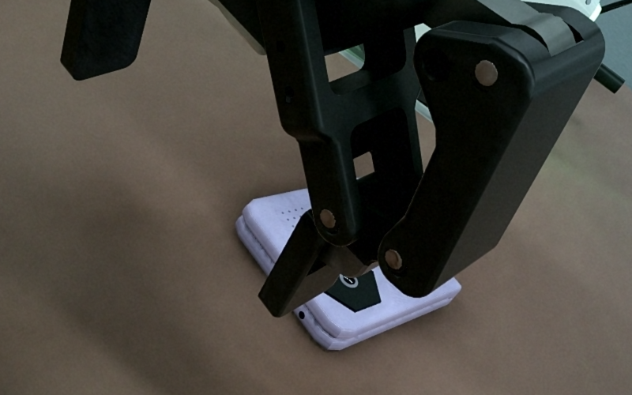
- Note to self: check how much farther the spot at [626, 332] is from the camera than the spot at [5, 118]. Tell me briefly.
- In this image, the spot at [626, 332] is behind the spot at [5, 118] by roughly 105 mm.
- How much extra depth does the spot at [278, 152] have over the spot at [423, 374]? Tell me briefly.
- The spot at [278, 152] is farther from the camera than the spot at [423, 374] by 67 mm.
- what is distance of the spot at [197, 186] to the camera
Tell me briefly.
- The spot at [197, 186] lies at roughly 380 mm from the camera.
- how far away is the spot at [139, 264] from the camera in this shot
Tell me briefly.
- The range from the camera to the spot at [139, 264] is 331 mm.
